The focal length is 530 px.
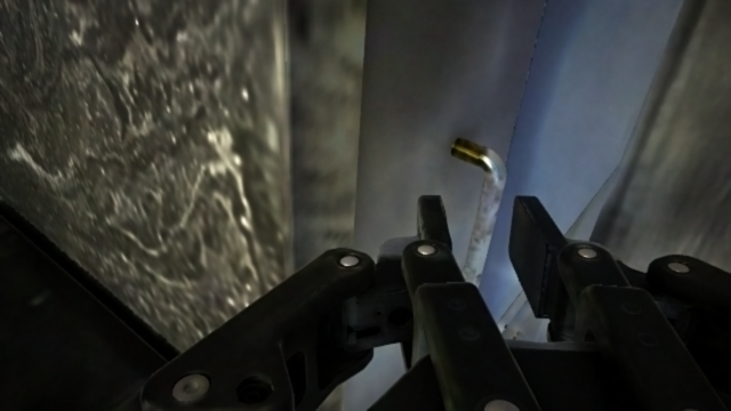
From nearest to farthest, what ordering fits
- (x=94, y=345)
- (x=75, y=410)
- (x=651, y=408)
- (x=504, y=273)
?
(x=651, y=408)
(x=75, y=410)
(x=94, y=345)
(x=504, y=273)

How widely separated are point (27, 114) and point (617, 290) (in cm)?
30.3

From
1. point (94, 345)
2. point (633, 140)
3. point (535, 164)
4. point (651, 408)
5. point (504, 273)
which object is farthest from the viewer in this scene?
point (633, 140)

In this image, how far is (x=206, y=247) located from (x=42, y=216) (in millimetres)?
198

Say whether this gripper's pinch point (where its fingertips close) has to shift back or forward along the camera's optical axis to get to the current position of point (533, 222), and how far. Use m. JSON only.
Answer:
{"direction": "back", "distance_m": 0.025}

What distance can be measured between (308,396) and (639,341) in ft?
0.21

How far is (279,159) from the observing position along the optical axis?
0.17 metres

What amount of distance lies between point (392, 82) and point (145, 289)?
185mm

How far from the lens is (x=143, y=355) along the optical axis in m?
0.29

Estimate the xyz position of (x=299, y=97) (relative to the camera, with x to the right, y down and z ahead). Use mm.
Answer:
(-19, -32, 155)

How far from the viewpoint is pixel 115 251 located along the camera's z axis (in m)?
0.29

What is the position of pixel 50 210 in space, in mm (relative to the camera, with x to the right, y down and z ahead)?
(-201, 3, 337)

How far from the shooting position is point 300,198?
6.94 inches

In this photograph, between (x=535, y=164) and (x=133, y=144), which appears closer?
(x=133, y=144)

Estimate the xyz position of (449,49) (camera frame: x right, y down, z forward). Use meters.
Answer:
(0.036, -0.067, 0.228)

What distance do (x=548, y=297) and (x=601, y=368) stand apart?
1.85 inches

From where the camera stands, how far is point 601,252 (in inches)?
4.86

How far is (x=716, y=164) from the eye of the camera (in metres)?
0.88

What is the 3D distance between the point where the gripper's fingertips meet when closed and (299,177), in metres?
0.06

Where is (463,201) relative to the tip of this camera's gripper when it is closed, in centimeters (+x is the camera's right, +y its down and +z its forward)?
(2.5, -0.8, 15.1)

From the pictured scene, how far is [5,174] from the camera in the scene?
0.36m

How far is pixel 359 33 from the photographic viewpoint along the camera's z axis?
166 millimetres

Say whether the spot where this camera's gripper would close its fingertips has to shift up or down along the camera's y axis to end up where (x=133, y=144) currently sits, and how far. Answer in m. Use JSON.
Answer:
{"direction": "up", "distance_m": 0.031}

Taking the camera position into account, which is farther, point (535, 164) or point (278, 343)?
point (535, 164)

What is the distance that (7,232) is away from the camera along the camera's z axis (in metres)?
0.36

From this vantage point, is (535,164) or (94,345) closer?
(94,345)
